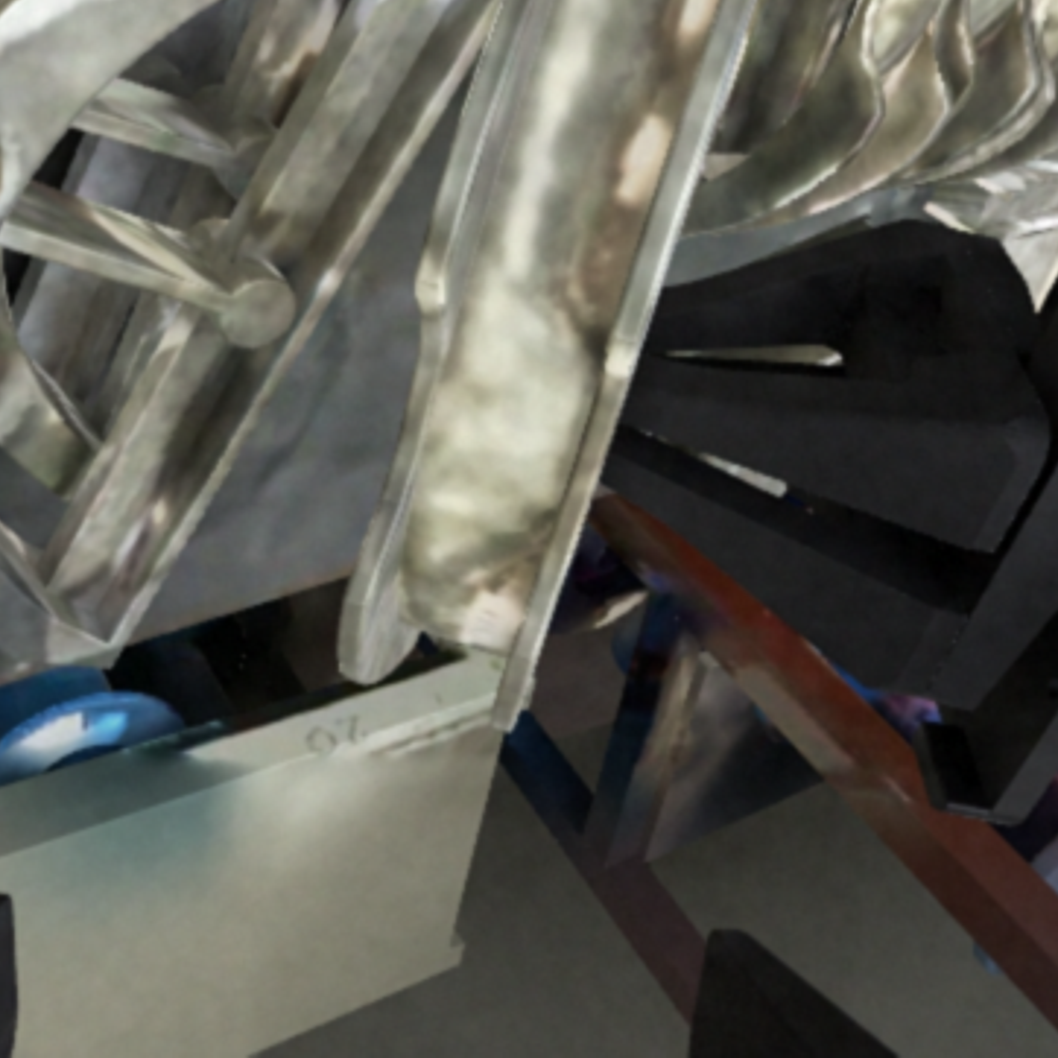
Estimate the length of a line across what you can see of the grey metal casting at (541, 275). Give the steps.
Real size: about 3.0 cm
Edges: (424, 237), (653, 312)
Size in pixels = sqrt((653 - 424)^2 + (312 - 237)^2) = 241 px
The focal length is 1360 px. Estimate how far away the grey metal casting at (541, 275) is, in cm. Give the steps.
Distance from the camera = focal length * real size / size in pixels = 1360 * 3.0 / 241 = 16.9 cm
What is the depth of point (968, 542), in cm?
18.9
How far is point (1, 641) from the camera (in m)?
0.292
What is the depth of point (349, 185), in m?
0.277
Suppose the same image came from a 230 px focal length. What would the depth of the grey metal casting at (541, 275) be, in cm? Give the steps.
Distance from the camera = focal length * real size / size in pixels = 230 * 3.0 / 241 = 2.9 cm
